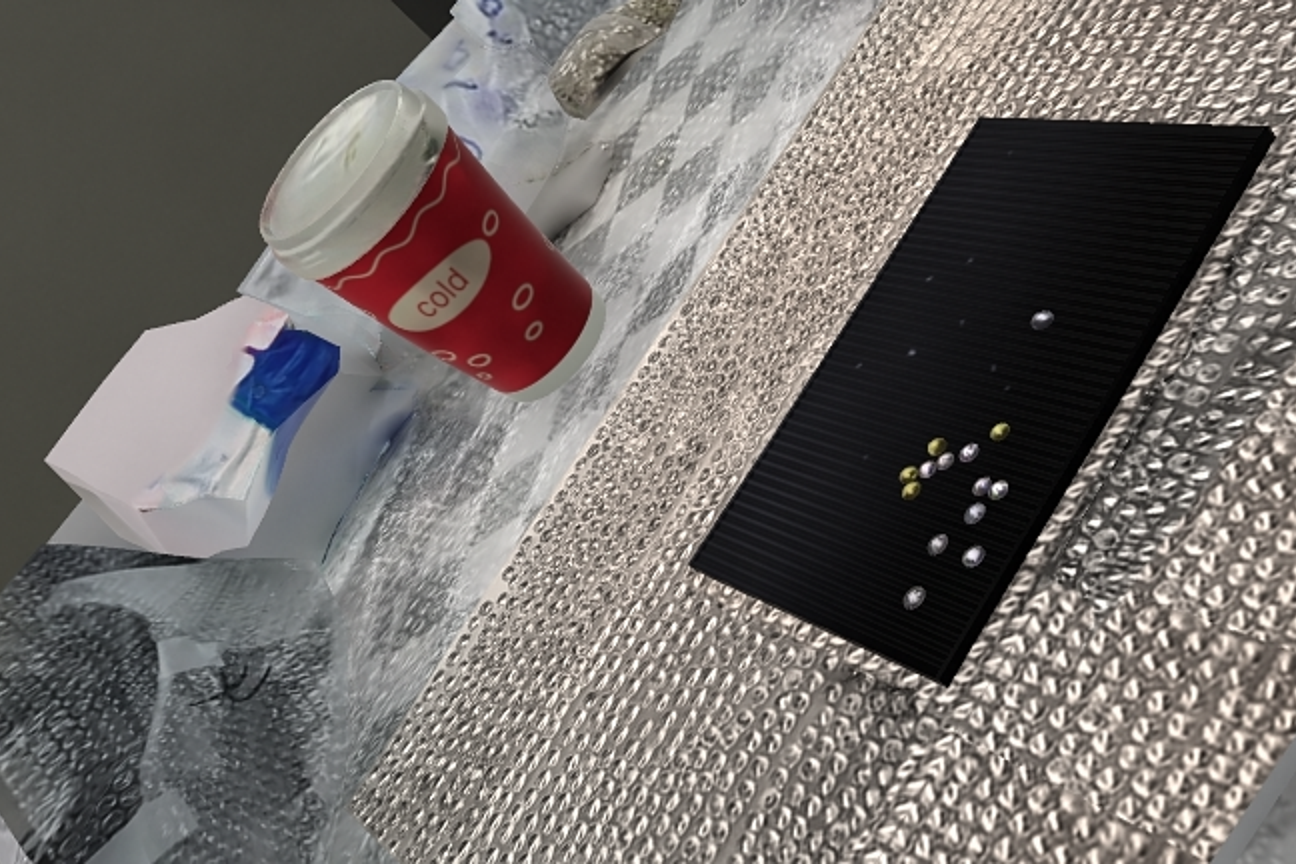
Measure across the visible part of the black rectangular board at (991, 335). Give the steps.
Actual size ≈ 17.8 cm
Edges: (817, 627), (1120, 122)
Size in pixels = √((1120 - 817)² + (627 - 122)²) = 589 px
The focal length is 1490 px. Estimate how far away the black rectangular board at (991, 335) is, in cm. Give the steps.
Depth = focal length × actual size / size in pixels = 1490 × 17.8 / 589 = 45.0 cm
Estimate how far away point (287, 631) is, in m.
0.619
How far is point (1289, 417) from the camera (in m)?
0.359
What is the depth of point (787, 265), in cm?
52.9
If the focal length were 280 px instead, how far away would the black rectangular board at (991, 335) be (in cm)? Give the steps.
Depth = focal length × actual size / size in pixels = 280 × 17.8 / 589 = 8.5 cm
